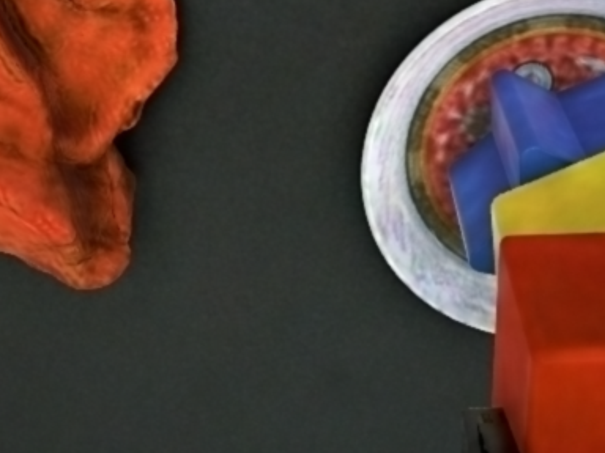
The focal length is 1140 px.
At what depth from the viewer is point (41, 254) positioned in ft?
0.778

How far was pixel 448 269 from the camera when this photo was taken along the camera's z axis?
267 millimetres

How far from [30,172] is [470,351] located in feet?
0.405

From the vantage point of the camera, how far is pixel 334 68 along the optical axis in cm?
25.3

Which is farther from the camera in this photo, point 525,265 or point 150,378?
point 150,378

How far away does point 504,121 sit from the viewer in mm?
229

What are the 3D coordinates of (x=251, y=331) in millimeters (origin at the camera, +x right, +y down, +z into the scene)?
(-13, 26, 288)

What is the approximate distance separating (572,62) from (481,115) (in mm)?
23

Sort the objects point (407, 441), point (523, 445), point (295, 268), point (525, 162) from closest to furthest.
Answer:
point (523, 445), point (525, 162), point (295, 268), point (407, 441)

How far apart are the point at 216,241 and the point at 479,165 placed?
6.8 centimetres

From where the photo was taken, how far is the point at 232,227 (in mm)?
274

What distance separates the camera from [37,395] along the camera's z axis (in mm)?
299

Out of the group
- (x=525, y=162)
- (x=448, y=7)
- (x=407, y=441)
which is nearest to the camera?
(x=525, y=162)

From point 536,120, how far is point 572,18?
2.9cm

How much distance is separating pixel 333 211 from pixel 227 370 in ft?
0.176

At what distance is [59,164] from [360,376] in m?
0.101

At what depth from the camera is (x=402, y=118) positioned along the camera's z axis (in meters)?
0.249

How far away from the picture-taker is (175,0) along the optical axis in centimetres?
24.6

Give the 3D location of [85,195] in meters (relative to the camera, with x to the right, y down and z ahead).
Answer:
(-0.046, -0.007, 0.244)

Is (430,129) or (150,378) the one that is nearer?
(430,129)

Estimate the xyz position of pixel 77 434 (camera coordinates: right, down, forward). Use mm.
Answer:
(-60, 55, 306)

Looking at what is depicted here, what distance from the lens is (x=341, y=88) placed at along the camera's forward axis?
0.838 feet

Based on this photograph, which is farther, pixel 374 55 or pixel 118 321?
pixel 118 321
